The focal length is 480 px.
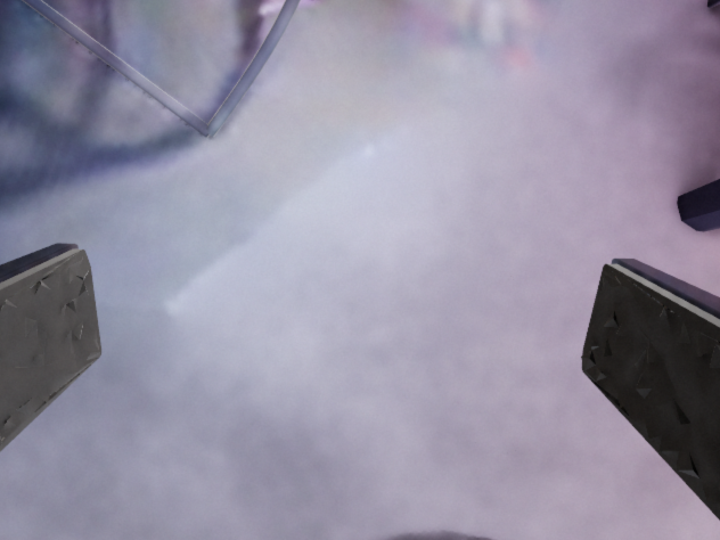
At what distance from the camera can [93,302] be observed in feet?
0.300

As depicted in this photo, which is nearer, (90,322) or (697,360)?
(697,360)

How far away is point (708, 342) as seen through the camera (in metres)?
0.065

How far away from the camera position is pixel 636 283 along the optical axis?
8.1cm

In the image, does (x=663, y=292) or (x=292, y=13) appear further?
(x=292, y=13)

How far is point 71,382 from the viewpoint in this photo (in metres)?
0.083

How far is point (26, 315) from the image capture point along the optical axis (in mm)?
71

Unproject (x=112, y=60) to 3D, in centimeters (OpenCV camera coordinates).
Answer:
(-33.3, -27.9, 64.5)

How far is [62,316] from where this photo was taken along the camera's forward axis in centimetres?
8.0

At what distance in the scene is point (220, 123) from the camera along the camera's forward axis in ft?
2.117

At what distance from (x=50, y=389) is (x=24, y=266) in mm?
21

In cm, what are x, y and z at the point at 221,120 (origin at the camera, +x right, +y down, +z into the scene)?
(-18.5, -19.8, 64.3)

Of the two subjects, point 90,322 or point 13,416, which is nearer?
point 13,416

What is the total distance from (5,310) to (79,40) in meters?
0.736

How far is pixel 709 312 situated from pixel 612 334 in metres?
0.020

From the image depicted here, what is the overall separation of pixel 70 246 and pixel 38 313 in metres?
0.017

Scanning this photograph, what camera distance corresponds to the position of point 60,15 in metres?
0.648

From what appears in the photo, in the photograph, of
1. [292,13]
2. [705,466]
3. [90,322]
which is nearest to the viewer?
[705,466]

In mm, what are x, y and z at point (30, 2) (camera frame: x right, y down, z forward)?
(-443, -358, 643)

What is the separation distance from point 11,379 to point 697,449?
95mm

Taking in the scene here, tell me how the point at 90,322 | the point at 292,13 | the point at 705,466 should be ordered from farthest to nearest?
the point at 292,13, the point at 90,322, the point at 705,466

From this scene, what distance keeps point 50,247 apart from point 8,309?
0.022 m

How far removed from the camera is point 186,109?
25.54 inches
